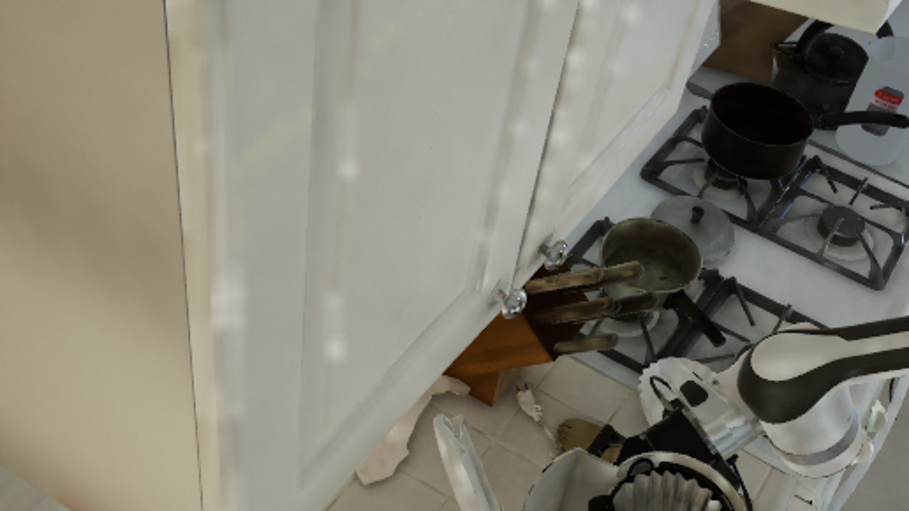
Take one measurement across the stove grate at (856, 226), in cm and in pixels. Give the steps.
Physical size ≈ 23.1 cm
Opposite edges: (784, 192), (905, 249)
Size in the image = √((905 − 784)² + (249 − 192)²) = 134 px
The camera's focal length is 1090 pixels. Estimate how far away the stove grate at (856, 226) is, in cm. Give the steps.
Depth = focal length × physical size ÷ size in the image = 1090 × 23.1 ÷ 134 = 187.9 cm
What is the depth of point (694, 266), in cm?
166.4
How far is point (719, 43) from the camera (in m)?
2.002
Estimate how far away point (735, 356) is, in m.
1.682
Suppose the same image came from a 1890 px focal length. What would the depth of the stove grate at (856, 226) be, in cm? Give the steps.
Depth = focal length × physical size ÷ size in the image = 1890 × 23.1 ÷ 134 = 325.8 cm
